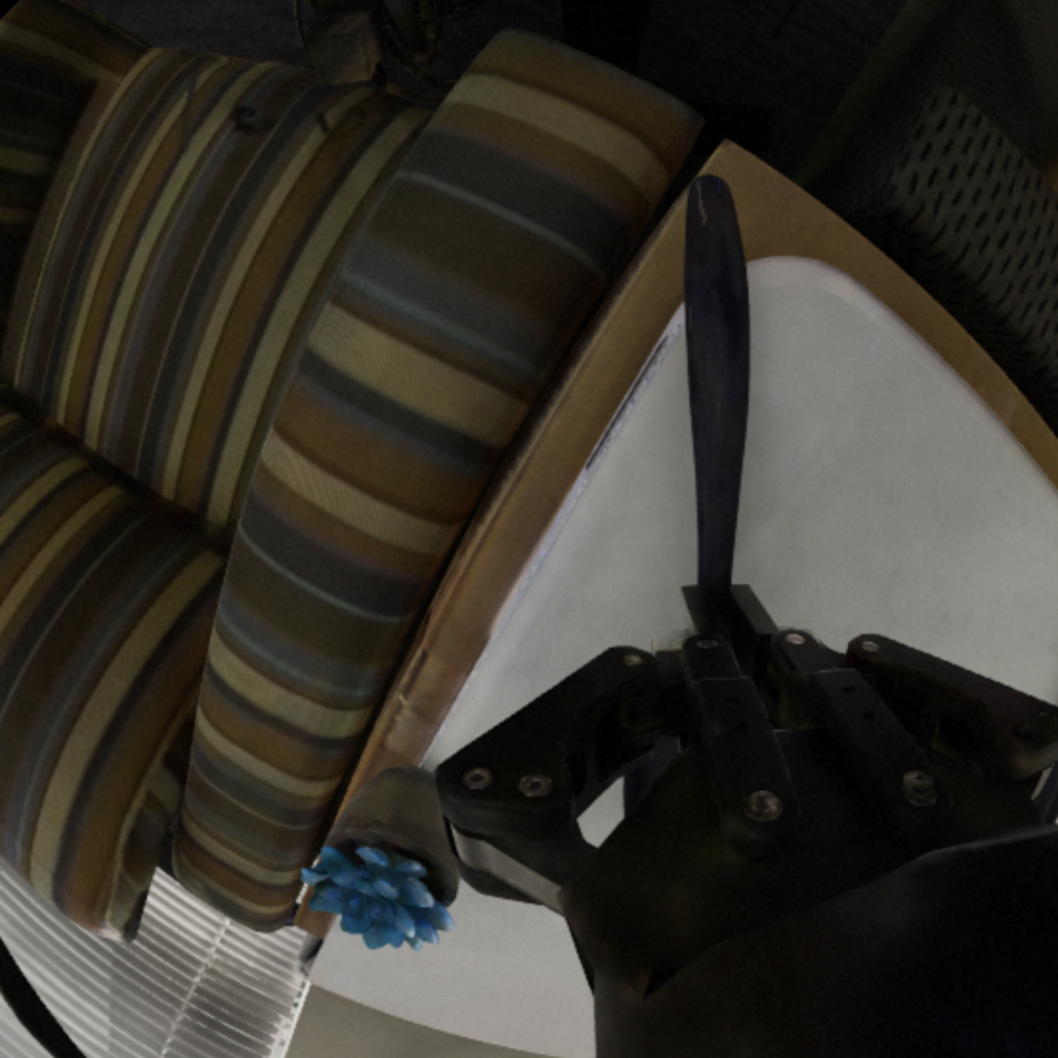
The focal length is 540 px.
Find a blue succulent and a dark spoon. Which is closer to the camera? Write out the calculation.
Blue succulent: pixel (400, 866), depth ≈ 17.3 cm
Dark spoon: pixel (717, 482), depth ≈ 15.1 cm
Comparison: 15.1 < 17.3
Answer: dark spoon
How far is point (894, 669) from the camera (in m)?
0.109
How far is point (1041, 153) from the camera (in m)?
0.304
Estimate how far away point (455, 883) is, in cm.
19.0
